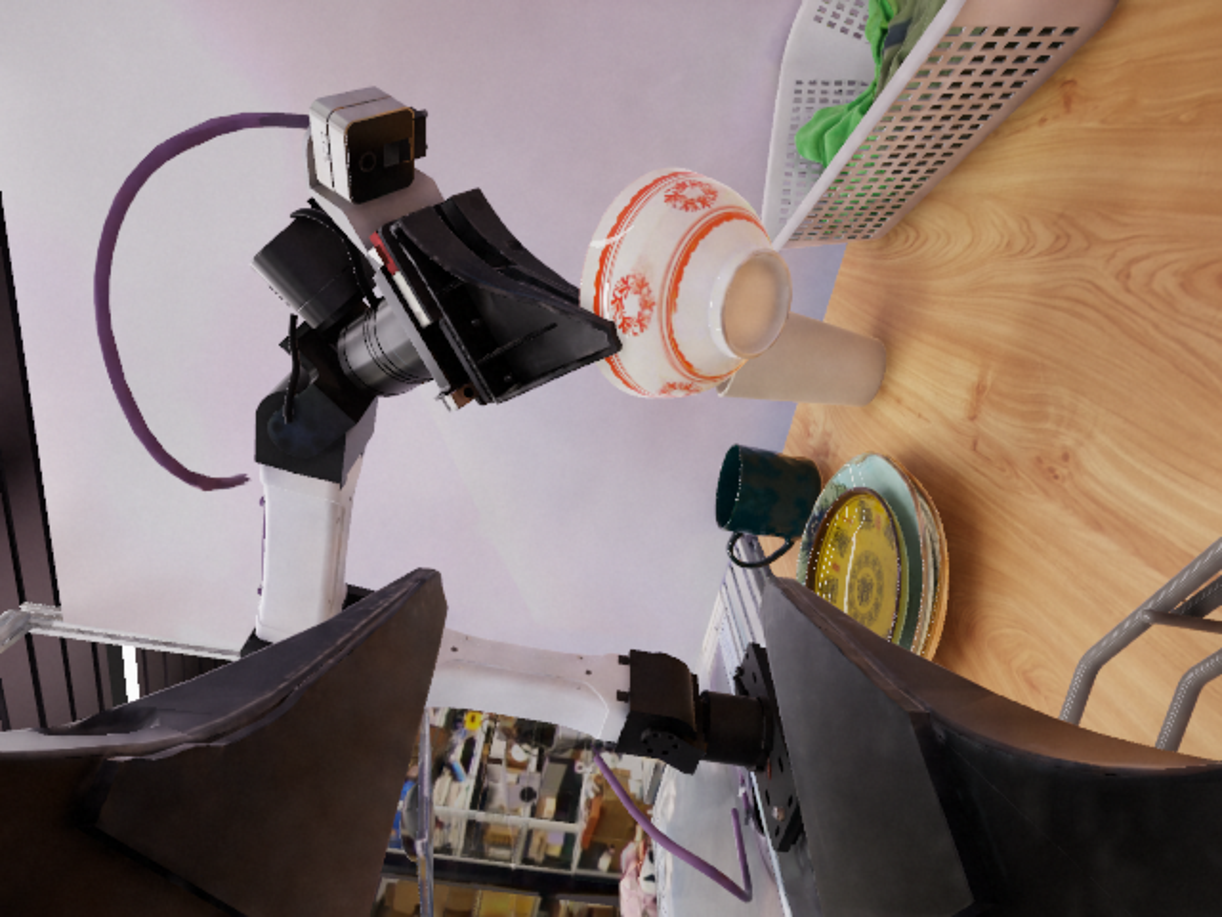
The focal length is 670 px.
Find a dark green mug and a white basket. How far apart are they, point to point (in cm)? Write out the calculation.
Dark green mug: at (749, 484), depth ≈ 63.1 cm
White basket: at (825, 48), depth ≈ 66.6 cm
Offset across the image ≈ 44.1 cm
Depth offset = 66.6 − 63.1 = 3.5 cm
Straight-line distance = √(offset across the image² + depth offset²) = √(44.1² + 3.5²) = 44.2 cm
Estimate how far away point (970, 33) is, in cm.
38.3
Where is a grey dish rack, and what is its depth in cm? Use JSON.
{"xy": [1179, 591], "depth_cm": 17.0}
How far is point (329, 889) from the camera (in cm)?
9.4
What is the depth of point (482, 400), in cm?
35.9
